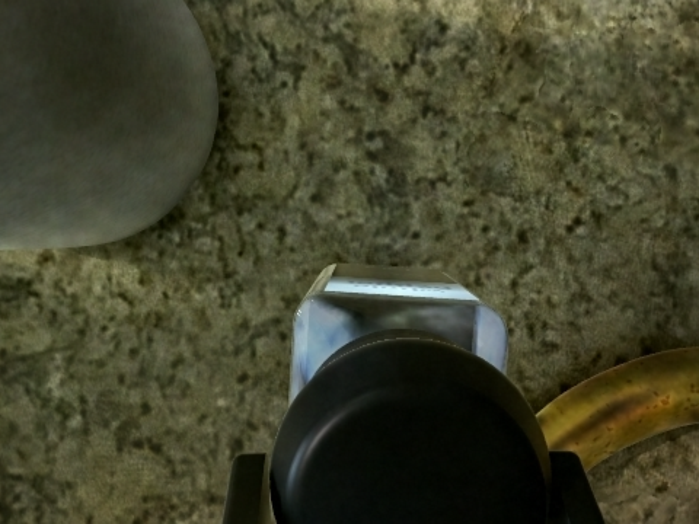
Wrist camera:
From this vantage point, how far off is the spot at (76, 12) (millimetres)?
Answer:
It's about 172 mm away.
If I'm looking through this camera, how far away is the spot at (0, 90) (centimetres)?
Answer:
15 cm from the camera.
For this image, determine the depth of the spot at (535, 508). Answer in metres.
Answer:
Its depth is about 0.12 m.
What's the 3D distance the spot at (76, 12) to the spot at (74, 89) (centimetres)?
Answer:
Somewhere around 2 cm.
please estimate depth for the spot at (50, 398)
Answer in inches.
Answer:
It's roughly 13 in from the lens.
